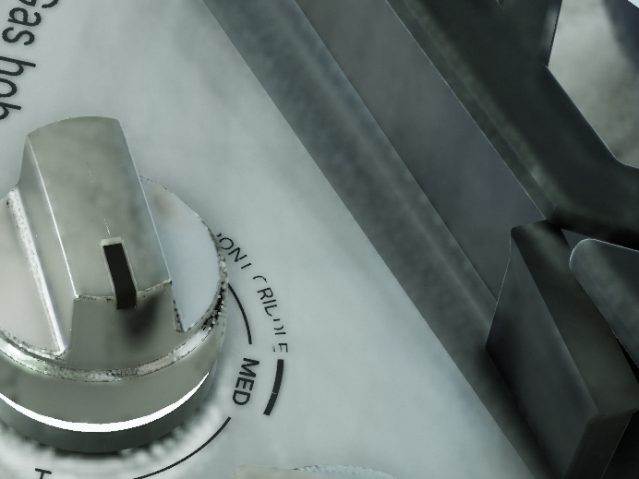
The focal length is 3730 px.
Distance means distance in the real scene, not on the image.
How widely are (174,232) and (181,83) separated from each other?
55mm

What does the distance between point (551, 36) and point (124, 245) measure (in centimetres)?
8.8

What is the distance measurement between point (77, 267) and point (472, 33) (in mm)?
85

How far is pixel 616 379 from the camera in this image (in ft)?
1.91

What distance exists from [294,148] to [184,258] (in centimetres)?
5.1

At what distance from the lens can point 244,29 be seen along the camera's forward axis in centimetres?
65.2

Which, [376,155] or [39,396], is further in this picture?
[376,155]

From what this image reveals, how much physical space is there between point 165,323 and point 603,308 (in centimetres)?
6.9

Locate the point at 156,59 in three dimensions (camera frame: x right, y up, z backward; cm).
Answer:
(-2.8, 3.1, -64.5)

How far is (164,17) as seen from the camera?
0.65 metres

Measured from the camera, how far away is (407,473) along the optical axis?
59.6cm

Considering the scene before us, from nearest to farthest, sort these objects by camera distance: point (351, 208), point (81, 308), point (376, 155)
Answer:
point (81, 308), point (351, 208), point (376, 155)

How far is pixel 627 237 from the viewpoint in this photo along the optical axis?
0.59 meters

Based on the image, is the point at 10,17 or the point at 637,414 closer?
the point at 637,414

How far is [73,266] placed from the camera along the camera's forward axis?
0.57 metres

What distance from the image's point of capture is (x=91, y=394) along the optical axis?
580mm

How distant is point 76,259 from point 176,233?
0.094 ft

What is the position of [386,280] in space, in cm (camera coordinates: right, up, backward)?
(1.1, -0.7, -62.0)

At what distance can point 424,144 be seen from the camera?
681 millimetres

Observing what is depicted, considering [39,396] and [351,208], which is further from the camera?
[351,208]

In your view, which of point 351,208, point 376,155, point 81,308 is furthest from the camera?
point 376,155

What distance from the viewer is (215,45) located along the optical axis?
648 mm

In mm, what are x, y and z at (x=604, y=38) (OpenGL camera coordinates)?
(53, 37, -692)
